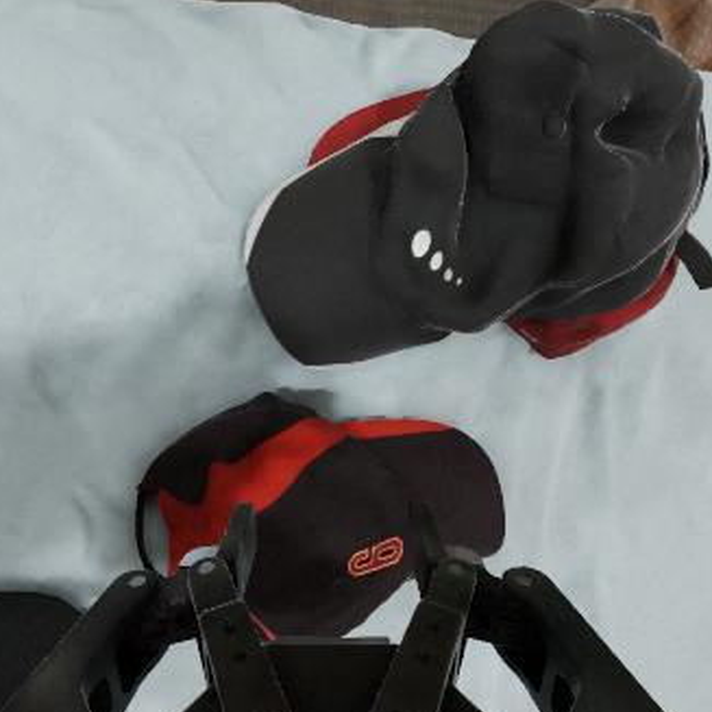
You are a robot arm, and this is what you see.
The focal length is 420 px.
how far ahead along the gripper direction is the dark grey cap located at [534, 212]
about 8.3 centimetres
displacement to the point at [708, 201], fingertip origin, gripper axes
right: 28.6 centimetres, then up: 14.9 centimetres, then forward: 19.8 centimetres
The dark grey cap located at [534, 212]: lateral and vertical shift needed to align the TCP?
right: 10.5 centimetres, then up: 12.9 centimetres
What lateral and vertical jog brings the TCP onto the line toward the point at [632, 42]?
right: 12.0 centimetres, then up: 18.6 centimetres
Please say distance from gripper finger tip until the point at [588, 96].
about 20.5 centimetres
Still short of the point at [632, 42] after the jaws advance 3.2 centimetres straight ahead? Return a boolean.
true
